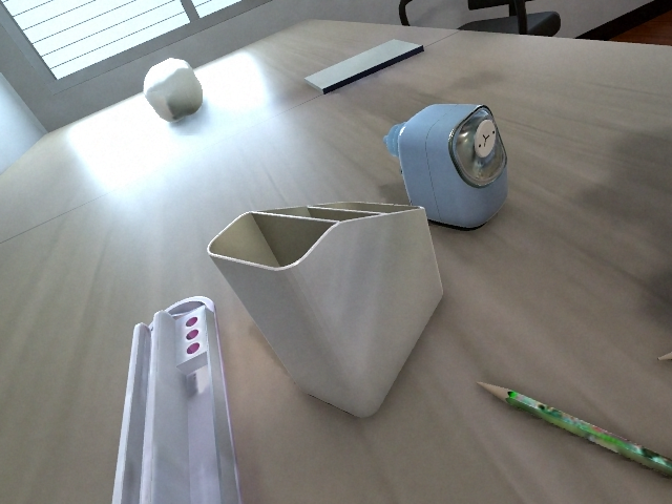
- How far do you reckon the light blue pencil sharpener at (463, 151) is from the green pencil at (603, 437)?
- 18.8 cm
- For the log: distance between the spot at pixel (30, 151) and the white notebook at (328, 79)?
- 124.2 cm
- What's the depth to the spot at pixel (30, 151)?
- 145.3 cm
- Find the distance between the white notebook at (328, 79) and the camera.
- 81.9 cm
- If you measured from the camera, would the spot at pixel (117, 159) or the green pencil at (603, 437) be closer?
- the green pencil at (603, 437)
- Camera-to-spot at pixel (542, 369) range?
- 22.3 cm
- what is the distance from camera to the spot at pixel (398, 230) minus the distance to the white pen holder at (287, 274)
- 5.6 cm
- So how far away from us is the light blue pencil sharpener at (463, 151) in this picture?
- 28.7 cm
